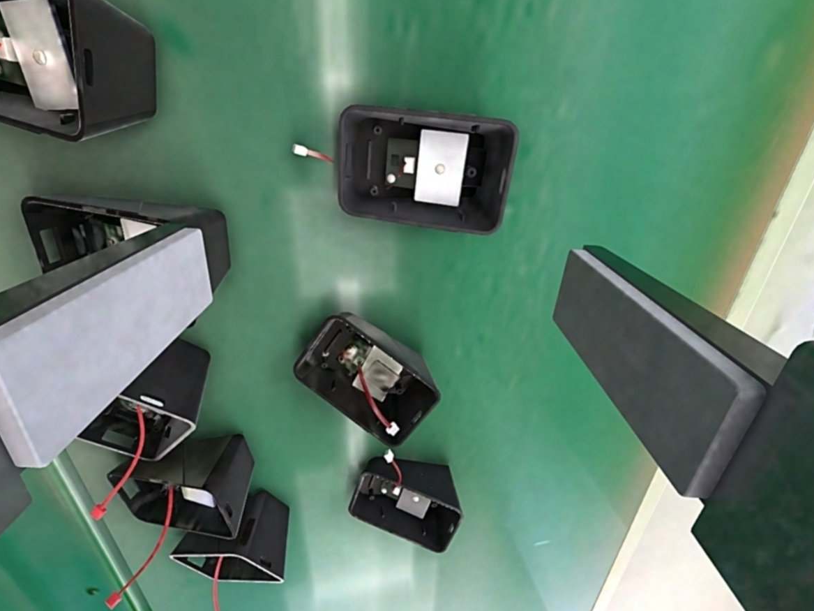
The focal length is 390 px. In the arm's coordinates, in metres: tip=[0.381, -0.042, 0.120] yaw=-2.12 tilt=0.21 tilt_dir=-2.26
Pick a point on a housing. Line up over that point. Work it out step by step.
Housing: pixel (429, 490)
Spot straight below the gripper: (350, 190)
Offset right in the image ≈ 0.046 m
Offset up in the image ≈ -0.172 m
Image right, in the arm's axes = (cos(yaw), sin(yaw)) = (cos(-2.12), sin(-2.12)) = (-0.522, -0.853)
Image up, in the arm's axes = (-sin(yaw), cos(yaw)) = (0.853, -0.522)
Move = offset right · image right + offset up · image up = 0.046 · (-0.522, -0.853) + (-0.172) · (0.853, -0.522) = (-0.171, 0.051) m
Goal = tip + move = (0.381, -0.042) + (-0.171, 0.051) = (0.210, 0.009) m
Length of the move = √((-0.171)² + 0.051²) = 0.178 m
Lined up before the move (within 0.02 m)? 0.178 ≥ 0.02, so no
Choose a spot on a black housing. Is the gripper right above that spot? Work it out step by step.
Black housing: pixel (83, 79)
Spot straight below the gripper: (350, 190)
Offset right in the image ≈ -0.074 m
Offset up in the image ≈ 0.035 m
Image right, in the arm's axes = (cos(yaw), sin(yaw)) = (cos(-2.12), sin(-2.12)) = (-0.522, -0.853)
Image up, in the arm's axes = (-sin(yaw), cos(yaw)) = (0.853, -0.522)
Move = offset right · image right + offset up · image up = -0.074 · (-0.522, -0.853) + 0.035 · (0.853, -0.522) = (0.068, 0.045) m
Goal = tip + move = (0.381, -0.042) + (0.068, 0.045) = (0.449, 0.003) m
Length of the move = √(0.068² + 0.045²) = 0.082 m
Lined up (within 0.02 m)? 0.082 ≥ 0.02, so no
